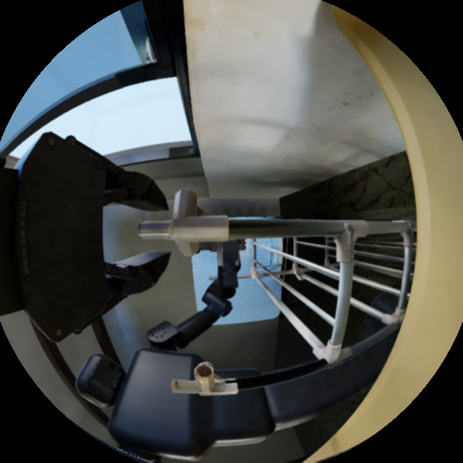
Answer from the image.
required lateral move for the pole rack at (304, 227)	right
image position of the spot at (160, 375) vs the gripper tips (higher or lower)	lower
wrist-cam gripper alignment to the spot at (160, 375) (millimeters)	left: 112, then down: 369
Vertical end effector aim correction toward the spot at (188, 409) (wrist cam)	down
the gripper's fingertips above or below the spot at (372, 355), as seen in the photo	above
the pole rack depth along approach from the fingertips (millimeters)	19
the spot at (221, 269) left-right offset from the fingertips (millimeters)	right: 7
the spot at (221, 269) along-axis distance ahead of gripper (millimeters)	368
